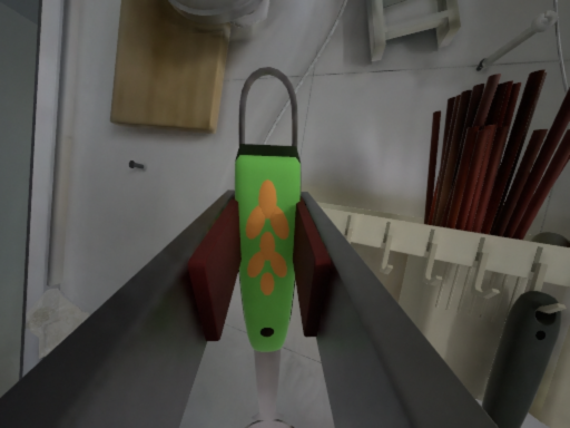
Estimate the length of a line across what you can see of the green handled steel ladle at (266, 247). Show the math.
Real size ~ 1.9 cm
Edge pixels: (240, 247), (292, 247)
Size in the image = 292 - 240 = 52 px
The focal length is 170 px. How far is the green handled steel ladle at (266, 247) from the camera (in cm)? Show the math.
Depth = focal length * real size / size in the image = 170 * 1.9 / 52 = 6.2 cm
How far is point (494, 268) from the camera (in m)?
0.14
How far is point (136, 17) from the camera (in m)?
0.33
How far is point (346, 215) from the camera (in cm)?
17.5
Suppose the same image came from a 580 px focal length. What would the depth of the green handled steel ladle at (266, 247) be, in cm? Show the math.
Depth = focal length * real size / size in the image = 580 * 1.9 / 52 = 21.2 cm
